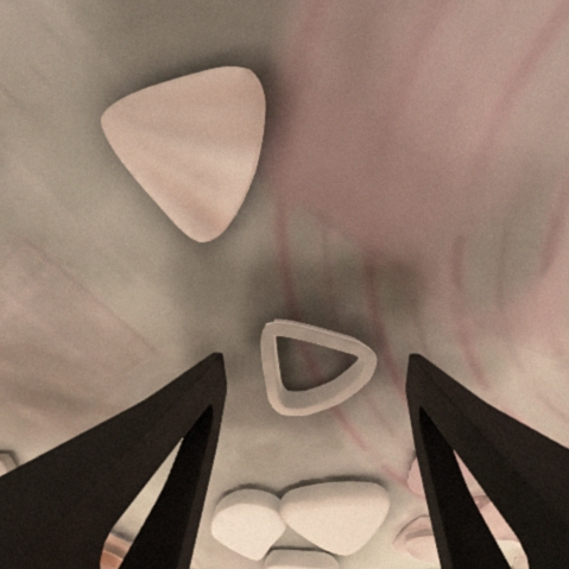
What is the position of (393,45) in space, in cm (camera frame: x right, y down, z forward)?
(2.5, -5.6, 8.2)

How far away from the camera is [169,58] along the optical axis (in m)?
0.089

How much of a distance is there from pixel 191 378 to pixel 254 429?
6.4cm

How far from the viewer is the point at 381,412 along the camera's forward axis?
0.138m

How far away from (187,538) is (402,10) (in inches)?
5.03

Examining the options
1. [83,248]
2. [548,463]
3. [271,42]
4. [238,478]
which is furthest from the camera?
[238,478]

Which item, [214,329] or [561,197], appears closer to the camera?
[561,197]

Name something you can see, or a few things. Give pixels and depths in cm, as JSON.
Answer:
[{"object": "white rounded triangular cutter", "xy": [269, 356], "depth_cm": 11.8}]

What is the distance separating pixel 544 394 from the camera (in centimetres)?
12.7

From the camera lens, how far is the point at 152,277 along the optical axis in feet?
0.392

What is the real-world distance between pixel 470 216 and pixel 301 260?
0.160ft

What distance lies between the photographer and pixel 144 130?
0.292 feet

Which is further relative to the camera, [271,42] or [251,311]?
[251,311]

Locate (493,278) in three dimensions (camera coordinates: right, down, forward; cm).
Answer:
(6.2, -0.2, 10.8)

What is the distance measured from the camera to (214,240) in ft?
0.365

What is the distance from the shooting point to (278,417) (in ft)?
0.470

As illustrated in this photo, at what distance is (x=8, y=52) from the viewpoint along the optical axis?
9.2 cm

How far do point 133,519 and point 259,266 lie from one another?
0.469 ft
